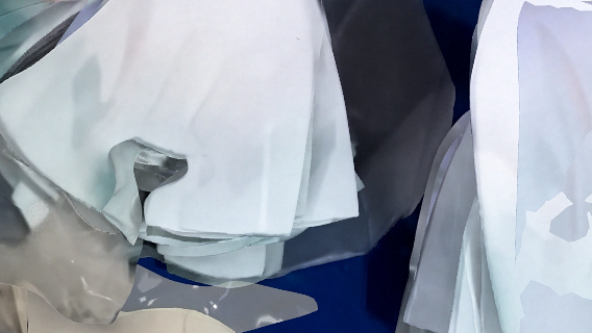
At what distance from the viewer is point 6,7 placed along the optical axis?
93.6 cm

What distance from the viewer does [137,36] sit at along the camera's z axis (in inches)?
32.55

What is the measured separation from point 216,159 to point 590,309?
13.22 inches

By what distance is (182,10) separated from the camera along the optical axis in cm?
82.3

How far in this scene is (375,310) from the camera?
897 mm

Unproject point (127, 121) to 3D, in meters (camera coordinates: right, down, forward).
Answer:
(-0.154, -0.042, 0.818)

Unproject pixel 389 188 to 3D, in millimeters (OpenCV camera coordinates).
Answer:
(103, 25, 981)

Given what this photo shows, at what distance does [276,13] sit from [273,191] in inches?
7.22

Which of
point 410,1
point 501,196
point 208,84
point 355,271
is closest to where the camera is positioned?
point 501,196

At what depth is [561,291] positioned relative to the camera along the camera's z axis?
2.353 ft

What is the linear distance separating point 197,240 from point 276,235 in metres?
0.078

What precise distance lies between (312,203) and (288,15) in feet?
0.608

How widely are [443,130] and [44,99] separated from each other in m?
0.457

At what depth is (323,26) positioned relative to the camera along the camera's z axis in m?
0.847

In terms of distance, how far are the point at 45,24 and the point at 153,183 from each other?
208mm

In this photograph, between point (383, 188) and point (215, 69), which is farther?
point (383, 188)

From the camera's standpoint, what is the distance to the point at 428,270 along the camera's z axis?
82.2 cm

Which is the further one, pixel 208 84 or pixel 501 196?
pixel 208 84

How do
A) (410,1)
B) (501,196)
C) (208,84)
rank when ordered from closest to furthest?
(501,196)
(208,84)
(410,1)

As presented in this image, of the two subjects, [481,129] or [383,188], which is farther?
[383,188]

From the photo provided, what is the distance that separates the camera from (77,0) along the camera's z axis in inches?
37.89

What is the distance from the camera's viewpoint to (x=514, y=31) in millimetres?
749

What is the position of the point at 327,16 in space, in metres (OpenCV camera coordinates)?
(0.041, -0.193, 1.142)
